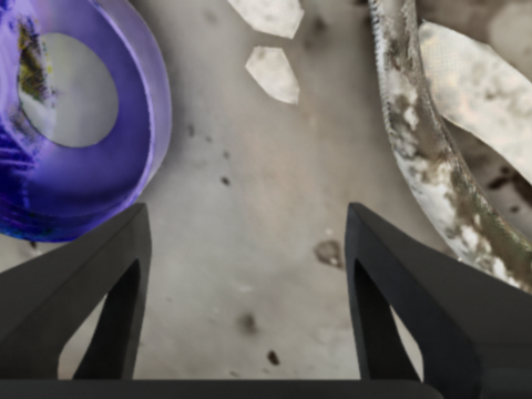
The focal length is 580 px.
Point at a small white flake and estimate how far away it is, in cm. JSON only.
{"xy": [282, 74], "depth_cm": 21.2}
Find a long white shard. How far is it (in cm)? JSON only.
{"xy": [486, 92], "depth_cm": 19.8}
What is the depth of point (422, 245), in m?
0.10
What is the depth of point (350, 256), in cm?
13.7
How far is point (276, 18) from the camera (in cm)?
20.4
